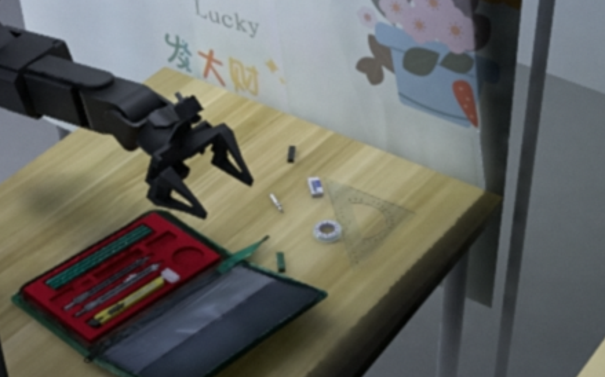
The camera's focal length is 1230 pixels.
[INFO] the clear set square at x=353, y=196 camera distance (m): 1.98
[INFO] pixel x=137, y=279 camera distance (m): 1.81
[INFO] pixel x=146, y=366 camera distance (m): 1.66
[INFO] pixel x=371, y=112 camera distance (m): 2.05
[INFO] pixel x=506, y=348 camera distance (m): 2.20
[INFO] pixel x=510, y=32 camera distance (m): 1.79
